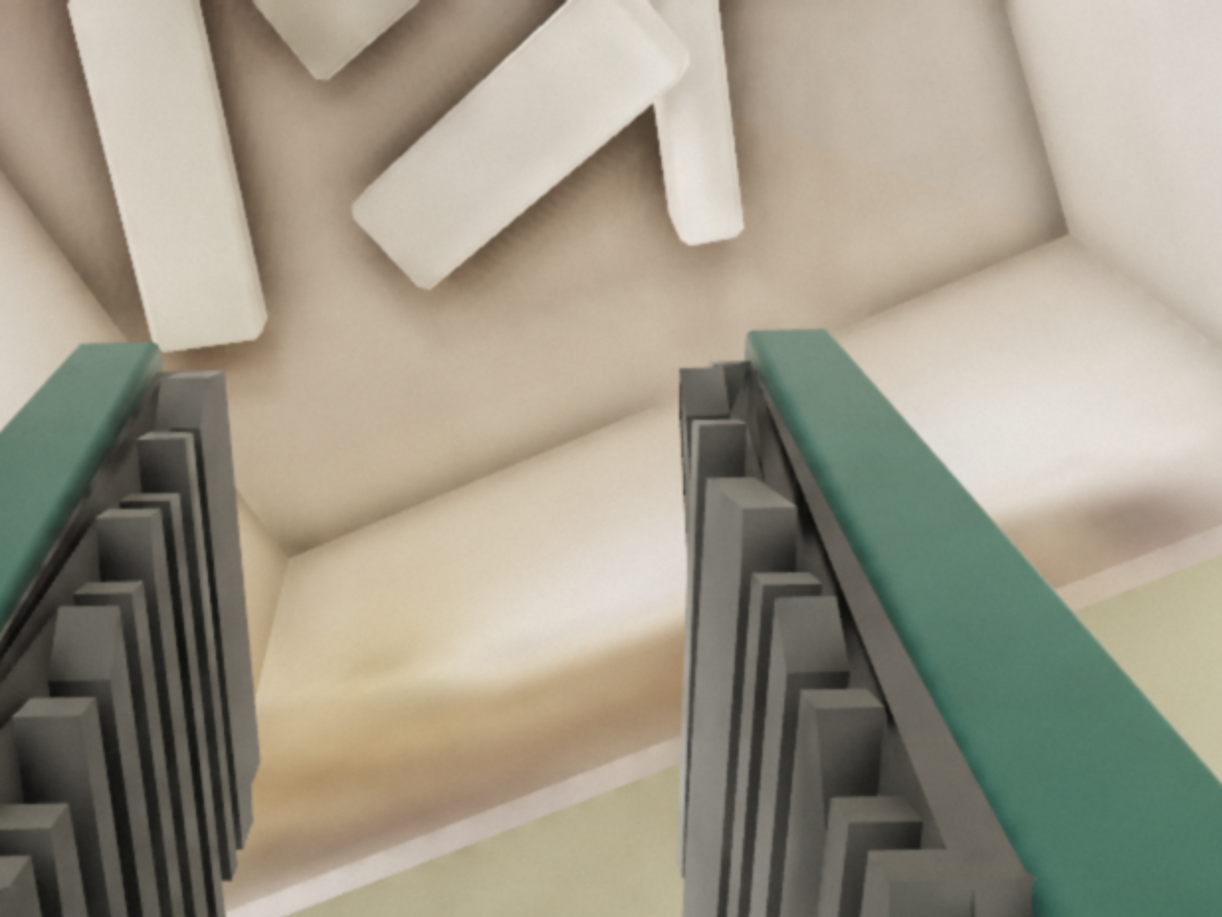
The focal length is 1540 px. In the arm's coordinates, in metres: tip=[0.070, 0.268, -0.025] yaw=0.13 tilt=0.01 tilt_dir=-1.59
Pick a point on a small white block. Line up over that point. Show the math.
Small white block: at (201, 294)
Going straight down, the gripper lands at: (464, 237)
Error right in the picture ≈ -0.024 m
Error up in the picture ≈ -0.005 m
Picture right, in the arm's axes = (cos(yaw), sin(yaw)) = (cos(0.13), sin(0.13)) = (0.992, 0.130)
Picture up, in the arm's axes = (-sin(yaw), cos(yaw)) = (-0.130, 0.992)
Move = error right * picture right + error up * picture up = -0.024 * (0.992, 0.130) + (-0.005) * (-0.130, 0.992) = (-0.023, -0.008) m
Goal = tip + move = (0.070, 0.268) + (-0.023, -0.008) = (0.047, 0.260) m
Distance to move = sqrt((-0.023)^2 + (-0.008)^2) = 0.024 m
Lined up before moving (within 0.02 m)? 0.024 >= 0.02, so no
